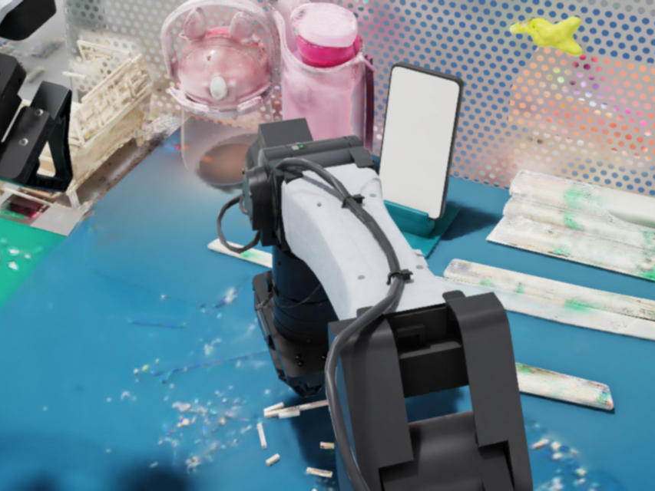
Depth estimate for the phone at pixel (410, 119), please. [inches] No need to be exact.
~45 in.

I want the one farther from the camera, point (577, 490) or the pink bunny cup at pixel (216, 146).
The pink bunny cup at pixel (216, 146).

please estimate depth for point (295, 75)
[inches] No need to be exact.
~45 in.

